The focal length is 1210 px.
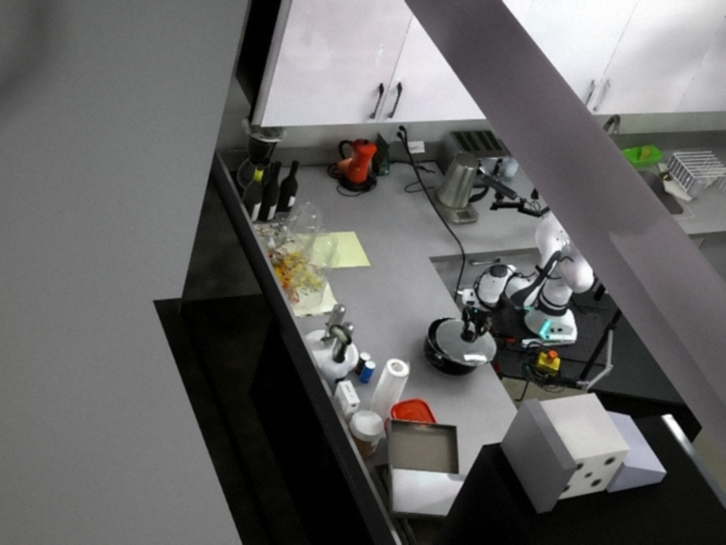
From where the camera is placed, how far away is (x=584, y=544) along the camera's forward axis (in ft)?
10.785

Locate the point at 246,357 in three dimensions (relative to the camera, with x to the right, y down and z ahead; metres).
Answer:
(-0.548, 0.397, 5.661)

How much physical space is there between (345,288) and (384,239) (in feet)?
1.278

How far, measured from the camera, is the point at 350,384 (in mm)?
4317

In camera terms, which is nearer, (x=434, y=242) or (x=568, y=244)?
(x=568, y=244)

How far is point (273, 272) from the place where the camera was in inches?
186.58

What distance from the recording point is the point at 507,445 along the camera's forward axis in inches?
135.27

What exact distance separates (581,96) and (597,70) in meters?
0.144

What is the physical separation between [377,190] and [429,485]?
1772 millimetres

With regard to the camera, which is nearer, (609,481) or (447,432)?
(609,481)

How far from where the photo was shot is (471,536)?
3.557m

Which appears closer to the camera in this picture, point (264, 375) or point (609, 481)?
point (609, 481)

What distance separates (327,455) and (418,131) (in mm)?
1667

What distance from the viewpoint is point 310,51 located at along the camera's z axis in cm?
457.5

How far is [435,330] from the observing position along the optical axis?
483.0 centimetres

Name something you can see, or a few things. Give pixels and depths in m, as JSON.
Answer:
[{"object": "silver electric kettle", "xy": [458, 182], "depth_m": 5.376}, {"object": "grey tray", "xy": [440, 440], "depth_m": 4.205}, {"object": "red moka pot", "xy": [364, 148], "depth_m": 5.284}]

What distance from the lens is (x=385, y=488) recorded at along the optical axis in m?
4.149

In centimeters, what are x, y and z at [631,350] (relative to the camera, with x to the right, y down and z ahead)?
(113.1, 32.8, 507.6)
